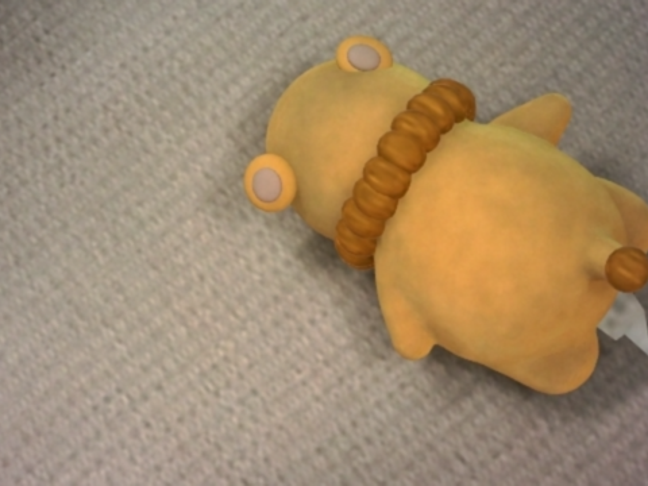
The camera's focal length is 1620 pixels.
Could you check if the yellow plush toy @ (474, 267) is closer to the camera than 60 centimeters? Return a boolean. False
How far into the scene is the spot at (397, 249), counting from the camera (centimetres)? 78.2 centimeters.
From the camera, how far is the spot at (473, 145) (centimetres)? 77.9 centimeters.
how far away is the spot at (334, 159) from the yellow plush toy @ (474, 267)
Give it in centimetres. 9.0 centimeters.
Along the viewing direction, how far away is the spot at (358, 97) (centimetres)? 79.5 centimeters.
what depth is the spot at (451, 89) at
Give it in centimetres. 79.8 centimeters.
